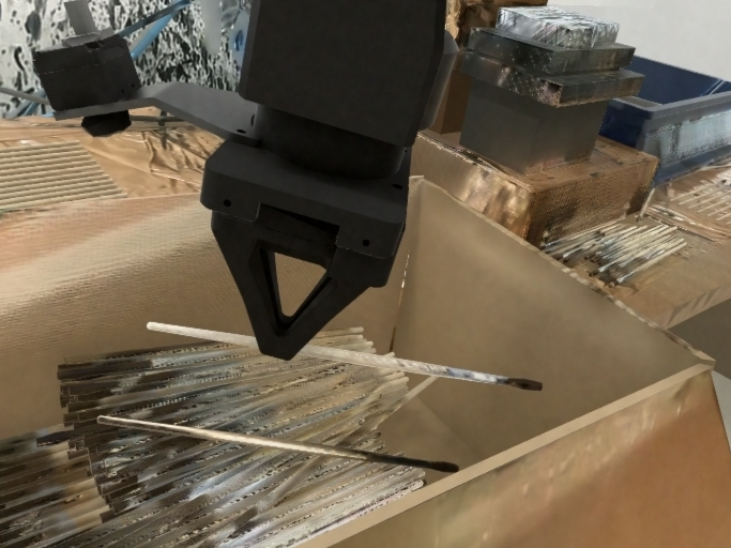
<question>From the brush @ x=304, y=374, how far is the white stained block @ x=544, y=23?</question>
<answer>Roughly 44.6 cm</answer>
<question>How much greater is the camera distance to the white stained block @ x=544, y=23 than to the brush @ x=304, y=374?</question>
<answer>Roughly 25.0 cm</answer>
<question>Please report the distance between the lens and pixel x=34, y=202.</question>
<answer>Roughly 61.0 cm</answer>
